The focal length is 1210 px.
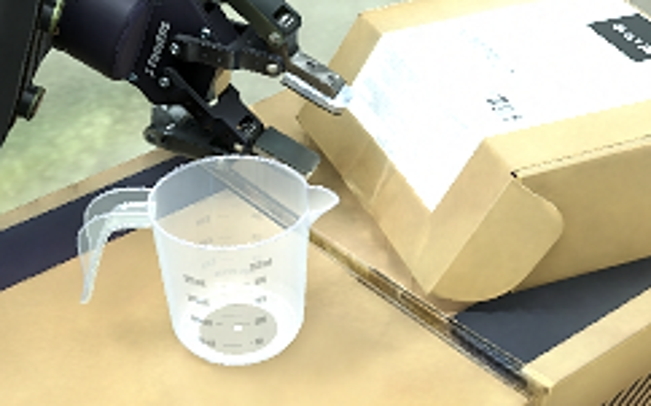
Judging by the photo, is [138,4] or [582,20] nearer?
[138,4]

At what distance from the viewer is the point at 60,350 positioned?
630 mm

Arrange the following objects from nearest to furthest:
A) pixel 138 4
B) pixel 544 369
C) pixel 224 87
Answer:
pixel 544 369 < pixel 138 4 < pixel 224 87

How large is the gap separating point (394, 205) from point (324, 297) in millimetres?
66

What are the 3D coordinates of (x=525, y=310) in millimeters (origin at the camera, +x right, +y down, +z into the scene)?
(107, 58, 657)

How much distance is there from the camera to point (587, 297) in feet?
2.188

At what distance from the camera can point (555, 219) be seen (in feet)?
2.064

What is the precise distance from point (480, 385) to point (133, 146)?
156.5 cm

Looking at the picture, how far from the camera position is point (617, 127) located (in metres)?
0.651

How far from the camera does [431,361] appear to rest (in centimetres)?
62.3

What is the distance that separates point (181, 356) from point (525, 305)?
0.615 ft

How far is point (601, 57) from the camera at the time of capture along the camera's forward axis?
0.711m

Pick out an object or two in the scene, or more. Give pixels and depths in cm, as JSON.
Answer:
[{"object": "small brown cardboard box", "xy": [525, 157], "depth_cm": 63.0}, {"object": "clear plastic measuring cup", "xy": [259, 254], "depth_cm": 56.9}]

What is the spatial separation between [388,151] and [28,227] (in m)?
0.221

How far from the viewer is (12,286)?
26.55 inches

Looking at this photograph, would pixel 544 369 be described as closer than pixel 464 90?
Yes

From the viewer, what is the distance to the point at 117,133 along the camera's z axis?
2.141 metres

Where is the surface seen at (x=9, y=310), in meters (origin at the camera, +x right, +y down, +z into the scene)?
(-0.174, 0.059, 0.657)
